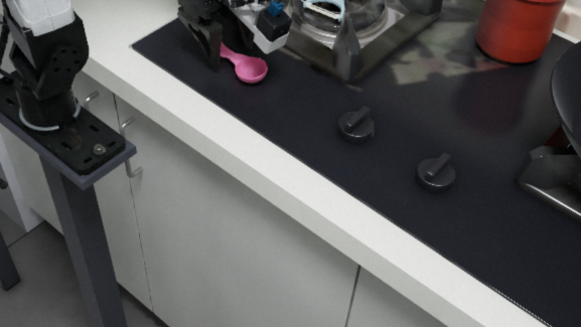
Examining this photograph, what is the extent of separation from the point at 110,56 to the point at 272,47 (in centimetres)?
25.3

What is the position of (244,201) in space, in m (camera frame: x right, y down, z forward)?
(-0.062, 0.051, 0.931)

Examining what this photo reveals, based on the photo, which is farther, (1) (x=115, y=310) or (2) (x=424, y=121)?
(1) (x=115, y=310)

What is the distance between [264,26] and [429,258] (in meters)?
0.321

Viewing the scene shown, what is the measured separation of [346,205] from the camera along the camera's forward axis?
79.4cm

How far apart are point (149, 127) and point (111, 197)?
308 mm

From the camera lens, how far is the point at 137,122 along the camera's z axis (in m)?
1.008

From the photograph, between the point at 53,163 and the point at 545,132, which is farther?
the point at 545,132

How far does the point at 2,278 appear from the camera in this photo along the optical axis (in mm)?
1559

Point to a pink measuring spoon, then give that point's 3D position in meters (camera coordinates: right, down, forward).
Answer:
[257,67], at (-0.044, -0.126, 0.923)

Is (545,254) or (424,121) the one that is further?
(424,121)

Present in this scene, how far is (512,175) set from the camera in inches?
32.71

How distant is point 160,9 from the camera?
102.2 cm

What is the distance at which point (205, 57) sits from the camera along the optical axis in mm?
945

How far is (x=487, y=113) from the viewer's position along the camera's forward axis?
2.958 ft

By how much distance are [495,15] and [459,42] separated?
80mm

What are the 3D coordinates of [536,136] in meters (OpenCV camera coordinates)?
(0.307, -0.034, 0.878)

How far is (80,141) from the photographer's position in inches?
32.13
